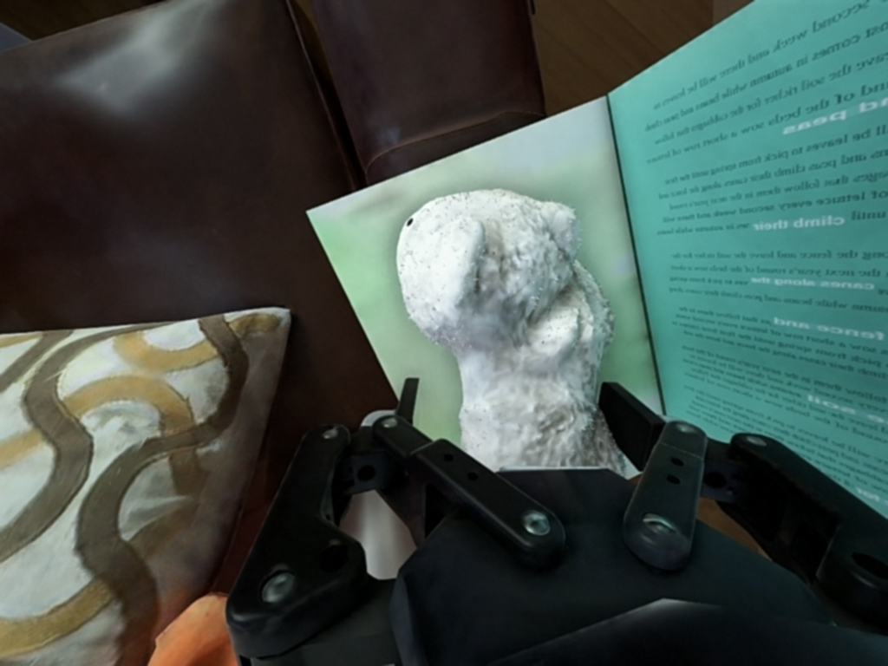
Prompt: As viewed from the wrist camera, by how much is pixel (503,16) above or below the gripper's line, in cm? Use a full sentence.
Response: To line the gripper up with pixel (503,16) in its own frame, it must move 18.2 cm up.

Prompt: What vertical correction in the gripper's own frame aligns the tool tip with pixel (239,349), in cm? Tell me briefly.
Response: Move the gripper 3.4 cm down.

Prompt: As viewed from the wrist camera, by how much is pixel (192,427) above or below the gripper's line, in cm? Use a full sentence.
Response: To line the gripper up with pixel (192,427) in its own frame, it must move 9.1 cm down.

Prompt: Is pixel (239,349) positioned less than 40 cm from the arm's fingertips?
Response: yes

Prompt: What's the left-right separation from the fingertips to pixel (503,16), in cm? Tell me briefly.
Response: Measured left/right from the fingertips, pixel (503,16) sits 0.1 cm left.

